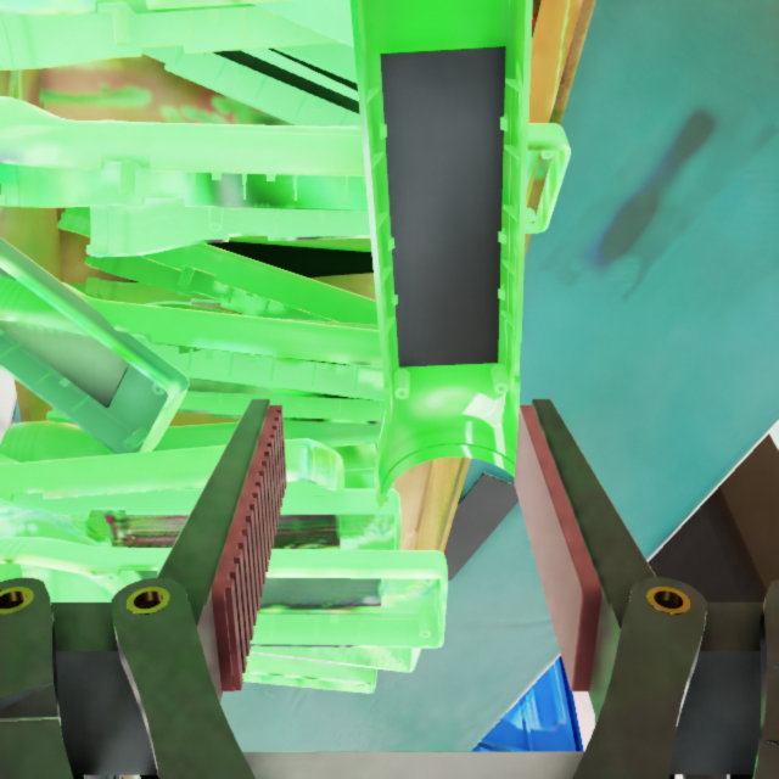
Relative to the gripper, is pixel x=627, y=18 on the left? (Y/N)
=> N.
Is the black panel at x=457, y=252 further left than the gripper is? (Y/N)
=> N.
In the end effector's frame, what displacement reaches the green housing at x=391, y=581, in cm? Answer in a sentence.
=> Shift 0.2 cm left, 10.4 cm down and 8.4 cm forward.
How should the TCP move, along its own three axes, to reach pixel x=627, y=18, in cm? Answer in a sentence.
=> Using the gripper's own axes, the move from the fingertips to pixel x=627, y=18 is 9.6 cm right, 9.4 cm up and 20.0 cm forward.
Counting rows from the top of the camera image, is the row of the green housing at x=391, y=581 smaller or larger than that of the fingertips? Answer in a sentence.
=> The row number is larger for the green housing at x=391, y=581.
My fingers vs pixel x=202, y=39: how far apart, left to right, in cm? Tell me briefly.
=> Around 6.2 cm left.
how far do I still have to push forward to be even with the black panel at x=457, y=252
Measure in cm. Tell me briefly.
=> Roughly 5.4 cm.
